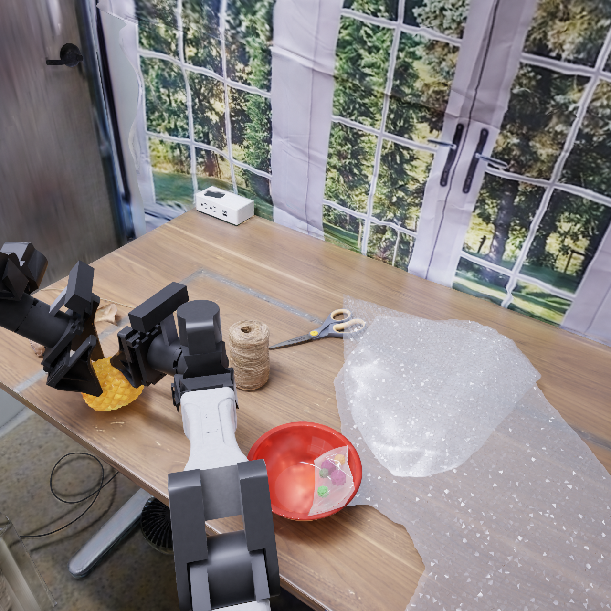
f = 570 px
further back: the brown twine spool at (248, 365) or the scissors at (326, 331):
scissors
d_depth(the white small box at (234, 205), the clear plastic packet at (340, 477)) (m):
0.63
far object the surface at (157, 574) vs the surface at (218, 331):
surface at (157, 574)
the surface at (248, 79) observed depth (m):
1.24
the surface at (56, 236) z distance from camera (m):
2.55
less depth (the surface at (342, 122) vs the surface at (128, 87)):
surface at (342, 122)
